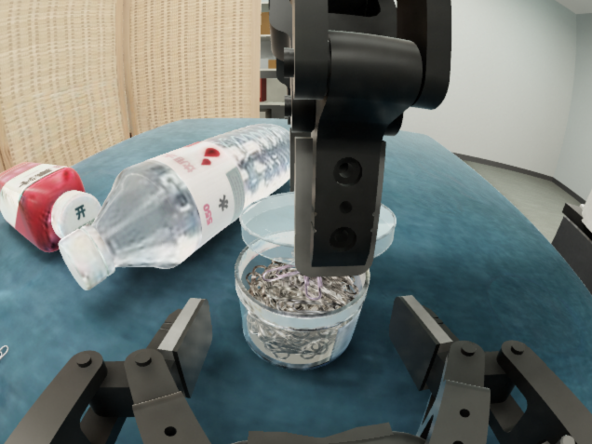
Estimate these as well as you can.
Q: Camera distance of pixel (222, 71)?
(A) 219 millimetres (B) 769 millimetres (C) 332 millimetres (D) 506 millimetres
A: B
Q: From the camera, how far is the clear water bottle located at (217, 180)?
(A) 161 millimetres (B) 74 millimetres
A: A
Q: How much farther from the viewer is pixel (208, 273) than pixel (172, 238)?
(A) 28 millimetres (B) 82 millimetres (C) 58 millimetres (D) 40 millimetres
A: A
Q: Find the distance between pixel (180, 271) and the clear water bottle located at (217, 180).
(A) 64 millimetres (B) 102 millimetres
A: A
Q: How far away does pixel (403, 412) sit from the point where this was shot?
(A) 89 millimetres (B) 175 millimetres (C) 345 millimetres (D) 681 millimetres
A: A
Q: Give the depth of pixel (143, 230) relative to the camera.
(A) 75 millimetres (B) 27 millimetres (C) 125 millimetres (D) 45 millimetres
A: C
